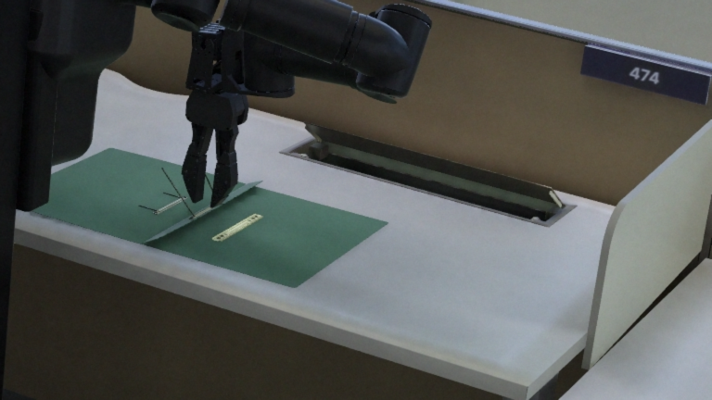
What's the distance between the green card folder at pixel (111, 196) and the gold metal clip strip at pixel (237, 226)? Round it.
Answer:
0.2 metres
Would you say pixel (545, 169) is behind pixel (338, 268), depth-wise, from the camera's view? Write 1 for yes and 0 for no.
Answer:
1
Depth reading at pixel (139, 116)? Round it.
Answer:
3.6 metres
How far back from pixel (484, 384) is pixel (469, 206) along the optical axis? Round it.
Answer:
0.6 metres
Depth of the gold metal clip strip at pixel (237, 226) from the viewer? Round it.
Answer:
3.2 metres
